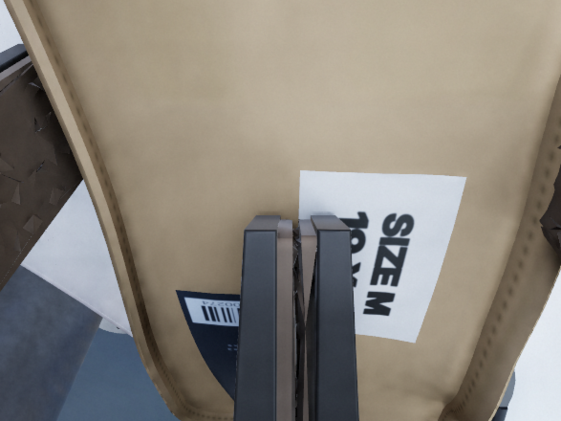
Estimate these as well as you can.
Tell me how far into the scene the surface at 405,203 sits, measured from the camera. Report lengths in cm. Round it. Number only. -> 7
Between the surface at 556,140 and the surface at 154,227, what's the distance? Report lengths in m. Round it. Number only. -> 0.07
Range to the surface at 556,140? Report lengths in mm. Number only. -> 65
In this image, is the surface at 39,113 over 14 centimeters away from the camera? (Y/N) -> N.
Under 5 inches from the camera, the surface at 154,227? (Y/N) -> Y.
